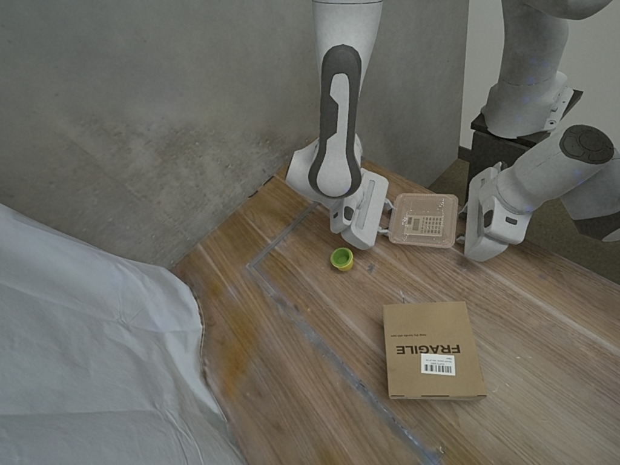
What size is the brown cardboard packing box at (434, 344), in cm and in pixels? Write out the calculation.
True span ≈ 15.7 cm
Edge pixels: (431, 302), (438, 398)
Span in pixels = sqrt((438 - 431)^2 + (398 - 302)^2) = 96 px
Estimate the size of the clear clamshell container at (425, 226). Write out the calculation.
True span ≈ 14.5 cm
Edge pixels: (391, 216), (456, 222)
Span in pixels = sqrt((456 - 391)^2 + (222 - 216)^2) = 65 px
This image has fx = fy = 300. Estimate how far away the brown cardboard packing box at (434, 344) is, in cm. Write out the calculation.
Depth = focal length * true span / span in pixels = 300 * 15.7 / 96 = 49.1 cm
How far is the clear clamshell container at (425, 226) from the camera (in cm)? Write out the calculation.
Depth = focal length * true span / span in pixels = 300 * 14.5 / 65 = 66.9 cm
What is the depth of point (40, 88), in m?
0.577
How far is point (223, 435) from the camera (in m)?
0.634
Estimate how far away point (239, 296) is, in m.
0.819
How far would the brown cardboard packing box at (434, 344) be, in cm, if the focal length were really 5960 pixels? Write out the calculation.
Depth = focal length * true span / span in pixels = 5960 * 15.7 / 96 = 974.7 cm
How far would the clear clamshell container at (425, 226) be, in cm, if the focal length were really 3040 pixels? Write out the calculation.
Depth = focal length * true span / span in pixels = 3040 * 14.5 / 65 = 678.2 cm
